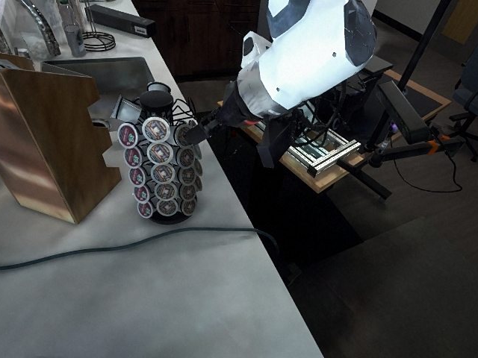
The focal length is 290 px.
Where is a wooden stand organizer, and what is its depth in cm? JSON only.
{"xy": [61, 156], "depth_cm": 61.2}
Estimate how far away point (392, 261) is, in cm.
185.1
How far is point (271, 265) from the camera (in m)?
0.74
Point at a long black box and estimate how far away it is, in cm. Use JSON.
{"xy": [139, 30], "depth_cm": 152.3}
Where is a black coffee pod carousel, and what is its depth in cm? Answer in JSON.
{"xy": [156, 97], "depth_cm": 58.3}
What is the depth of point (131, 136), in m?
0.57
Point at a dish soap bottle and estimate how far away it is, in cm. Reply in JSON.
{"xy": [69, 19], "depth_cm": 119.7}
